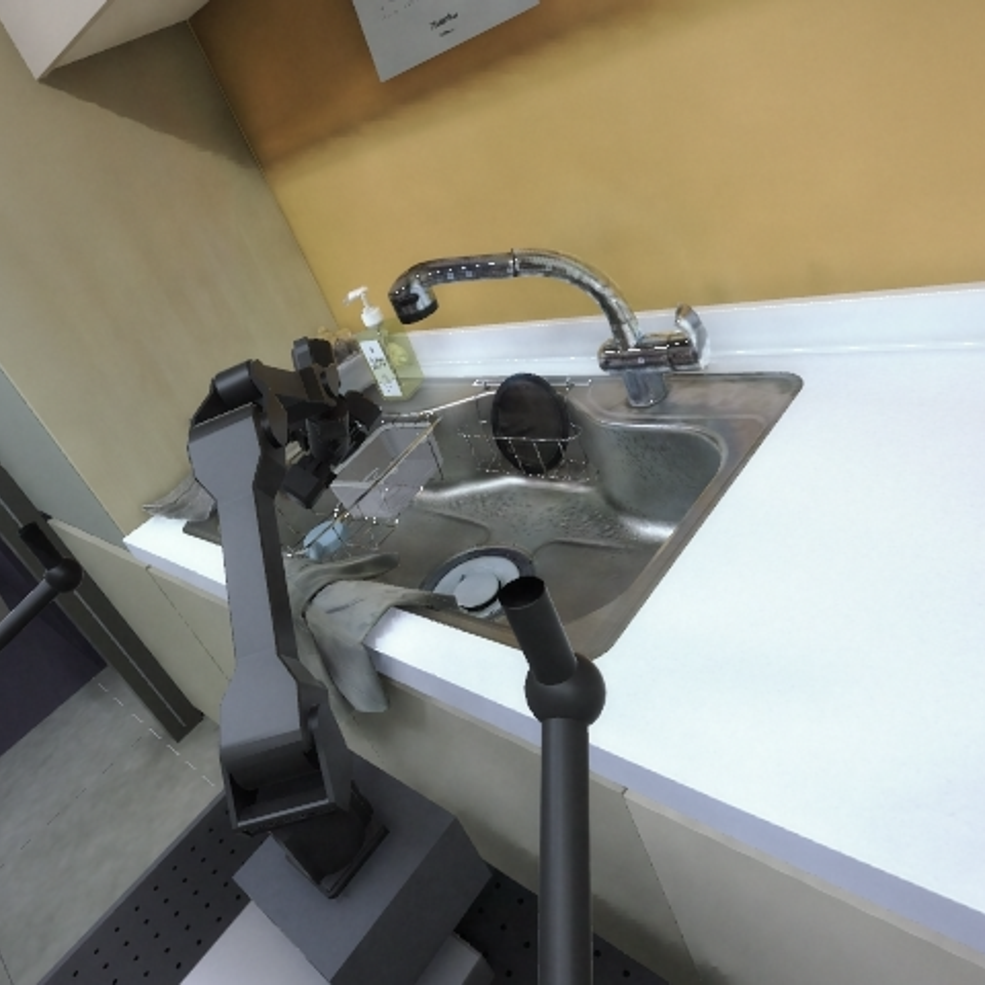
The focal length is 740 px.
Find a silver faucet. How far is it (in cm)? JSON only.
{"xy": [684, 347], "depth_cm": 87.6}
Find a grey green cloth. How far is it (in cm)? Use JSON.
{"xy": [349, 606], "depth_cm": 81.9}
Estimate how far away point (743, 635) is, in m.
0.593
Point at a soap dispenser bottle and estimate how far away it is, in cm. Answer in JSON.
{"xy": [390, 376], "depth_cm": 129.2}
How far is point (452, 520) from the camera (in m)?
1.287
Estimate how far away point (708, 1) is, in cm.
76.1
